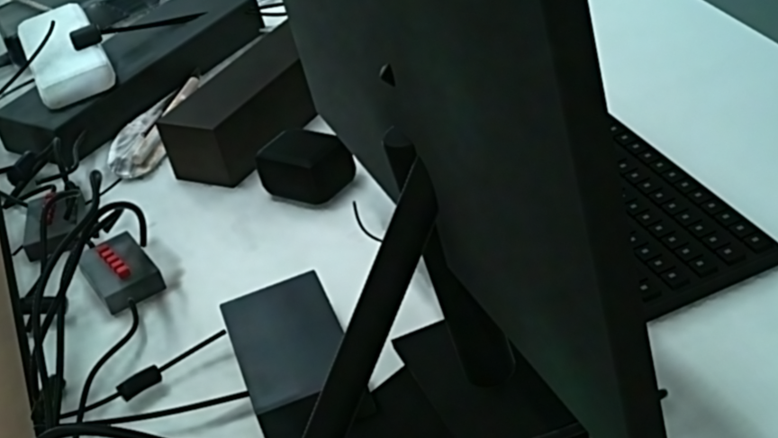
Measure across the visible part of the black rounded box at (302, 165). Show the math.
Actual size: about 9.1 cm
Opposite edges: (254, 157), (355, 175)
Apparent size = sqrt((355 - 254)^2 + (175 - 157)^2) = 103 px
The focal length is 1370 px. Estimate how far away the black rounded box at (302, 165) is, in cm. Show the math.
Distance = focal length * actual size / apparent size = 1370 * 9.1 / 103 = 121.0 cm
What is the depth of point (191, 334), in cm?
109.8
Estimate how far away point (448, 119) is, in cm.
73.4
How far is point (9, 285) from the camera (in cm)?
122.4
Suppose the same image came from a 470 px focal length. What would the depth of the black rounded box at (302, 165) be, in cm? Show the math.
Distance = focal length * actual size / apparent size = 470 * 9.1 / 103 = 41.5 cm
